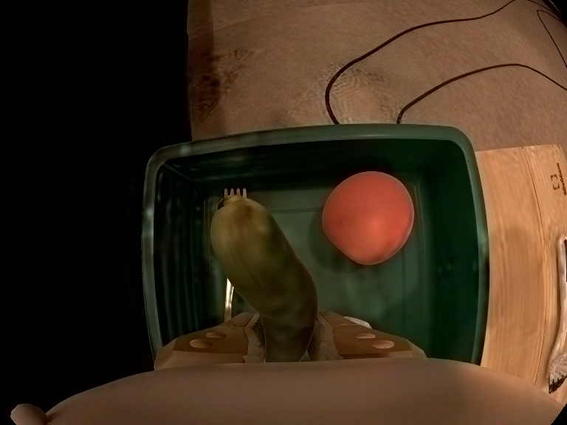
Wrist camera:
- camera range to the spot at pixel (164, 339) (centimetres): 14.6
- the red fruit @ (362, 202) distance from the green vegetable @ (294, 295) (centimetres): 8.3
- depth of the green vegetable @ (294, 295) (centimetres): 9.4
